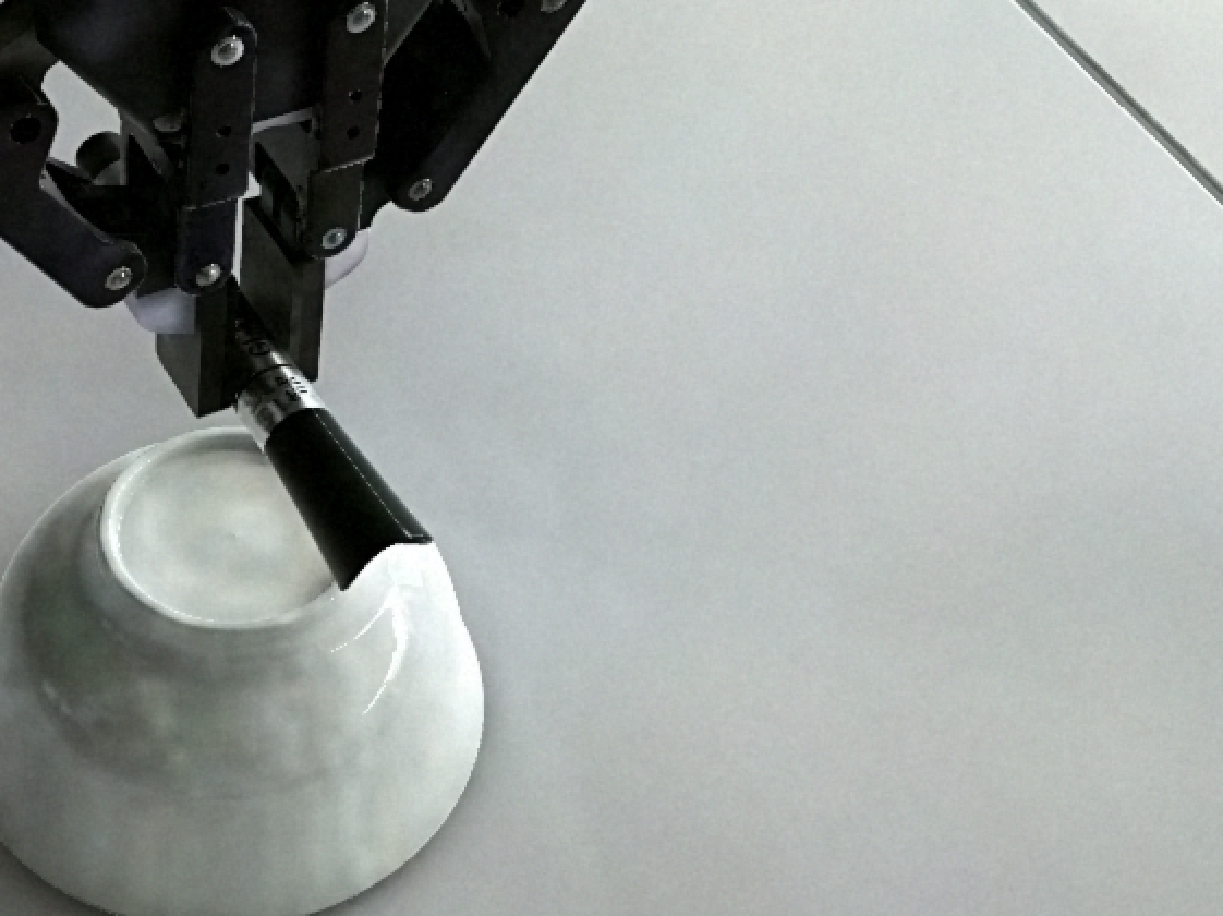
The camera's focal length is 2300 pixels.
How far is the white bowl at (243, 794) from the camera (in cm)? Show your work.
Physical size ≈ 11.5 cm
Opposite edges: (6, 570), (436, 830)
Size in pixels = √((436 − 6)² + (830 − 570)²) = 502 px
Distance from the camera = focal length × physical size / size in pixels = 2300 × 11.5 / 502 = 52.7 cm
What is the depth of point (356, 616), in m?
0.52
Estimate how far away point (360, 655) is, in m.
0.52
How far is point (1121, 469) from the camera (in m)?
0.67
